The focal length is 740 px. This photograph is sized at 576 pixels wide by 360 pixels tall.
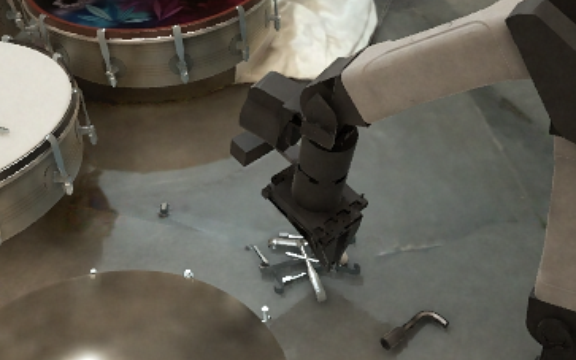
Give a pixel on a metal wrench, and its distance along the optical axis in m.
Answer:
(395,338), 0.835 m

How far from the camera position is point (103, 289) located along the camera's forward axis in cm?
76.4

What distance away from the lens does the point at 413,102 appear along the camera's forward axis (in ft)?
2.130

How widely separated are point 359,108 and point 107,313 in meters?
0.301

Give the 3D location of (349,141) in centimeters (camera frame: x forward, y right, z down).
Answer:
(75.3, 6.3, -3.9)

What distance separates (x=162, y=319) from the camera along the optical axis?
70.9 cm

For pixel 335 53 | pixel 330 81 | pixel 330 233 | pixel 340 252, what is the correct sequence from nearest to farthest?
pixel 330 81 < pixel 330 233 < pixel 340 252 < pixel 335 53

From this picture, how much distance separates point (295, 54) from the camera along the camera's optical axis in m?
1.270

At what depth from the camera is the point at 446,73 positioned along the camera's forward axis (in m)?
0.613

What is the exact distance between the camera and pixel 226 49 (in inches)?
45.28

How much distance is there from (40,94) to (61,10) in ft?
0.730

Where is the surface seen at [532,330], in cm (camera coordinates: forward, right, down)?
(72.4, 24.6, 15.2)

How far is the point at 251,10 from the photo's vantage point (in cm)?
113.8

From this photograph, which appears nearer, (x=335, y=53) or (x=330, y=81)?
(x=330, y=81)

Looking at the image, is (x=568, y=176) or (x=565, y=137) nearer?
(x=565, y=137)

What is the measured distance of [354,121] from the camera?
2.261ft

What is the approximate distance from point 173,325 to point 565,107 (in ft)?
1.317

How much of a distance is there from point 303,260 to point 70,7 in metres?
0.527
